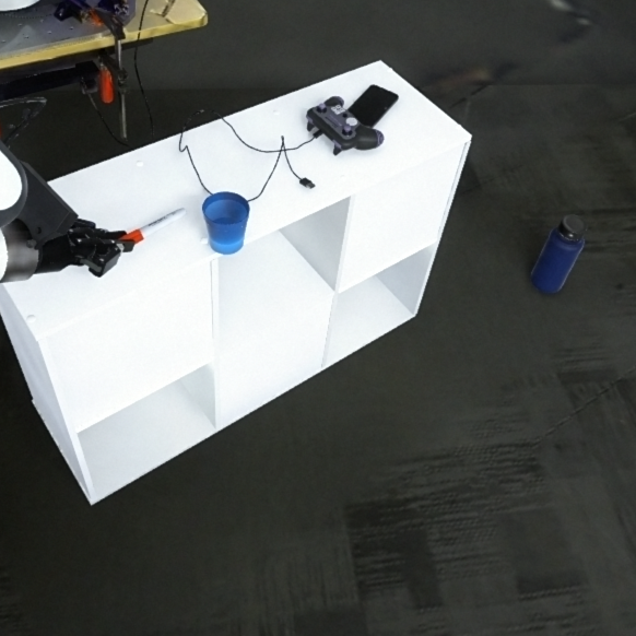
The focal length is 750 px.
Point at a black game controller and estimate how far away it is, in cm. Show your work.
Pixel: (319, 116)
Edge pixels: (315, 107), (366, 150)
Apparent span = √((366 − 315)² + (150 − 107)²) = 67 px
Physical span ≈ 13.2 cm
Depth = focal length × physical span / apparent span = 750 × 13.2 / 67 = 147.8 cm
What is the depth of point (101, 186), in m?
1.32
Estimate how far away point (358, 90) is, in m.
1.58
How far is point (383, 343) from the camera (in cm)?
191.9
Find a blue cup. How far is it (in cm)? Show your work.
Pixel: (226, 219)
Edge pixels: (226, 191), (226, 254)
Apparent span = 254 − 191 = 63 px
Physical span ≈ 10.3 cm
Depth = focal length × physical span / apparent span = 750 × 10.3 / 63 = 122.6 cm
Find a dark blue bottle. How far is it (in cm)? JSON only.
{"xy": [563, 242], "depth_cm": 195.3}
